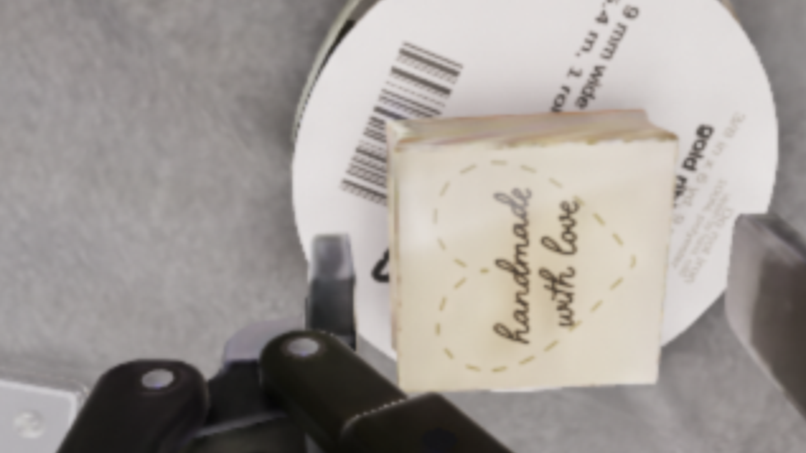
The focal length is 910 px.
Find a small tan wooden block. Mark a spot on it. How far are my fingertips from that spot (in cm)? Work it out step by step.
Where the fingertips would meet: at (534, 258), depth: about 16.9 cm
Small tan wooden block: at (553, 212), depth: about 16.4 cm
Ahead = object depth - fingertip depth = 16.4 - 16.9 = -0.5 cm
Right of the fingertips: about 0.2 cm
Down from the fingertips: about -0.9 cm
Straight-line distance = sqrt(ahead^2 + right^2 + down^2) = sqrt((-0.5)^2 + 0.2^2 + (-0.9)^2) = 1.0 cm
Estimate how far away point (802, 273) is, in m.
0.137
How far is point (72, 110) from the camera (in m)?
0.206
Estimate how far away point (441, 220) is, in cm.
16.5
